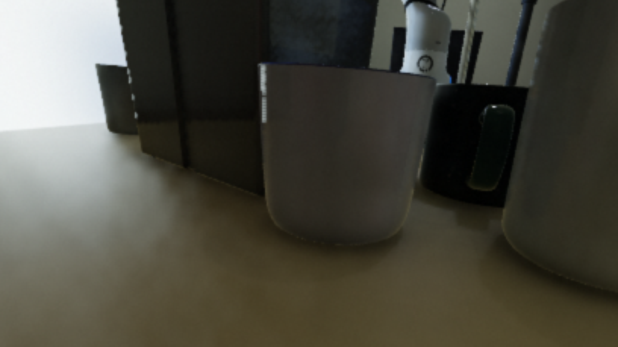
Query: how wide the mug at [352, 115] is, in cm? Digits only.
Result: 8.2
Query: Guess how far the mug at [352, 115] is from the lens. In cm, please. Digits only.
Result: 13.7
